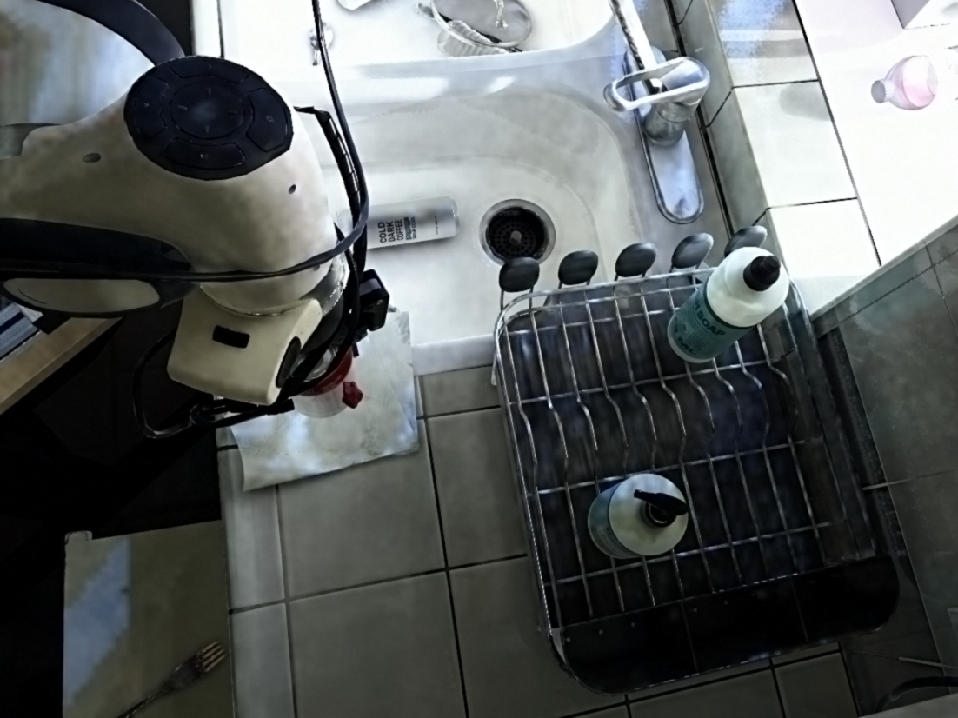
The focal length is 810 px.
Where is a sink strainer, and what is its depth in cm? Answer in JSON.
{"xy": [528, 241], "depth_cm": 117.0}
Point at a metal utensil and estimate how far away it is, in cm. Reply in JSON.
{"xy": [180, 679], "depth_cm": 81.7}
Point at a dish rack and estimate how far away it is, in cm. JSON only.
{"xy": [801, 331], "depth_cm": 82.8}
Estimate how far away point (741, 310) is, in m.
0.692
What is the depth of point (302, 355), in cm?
64.1
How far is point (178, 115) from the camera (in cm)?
36.2
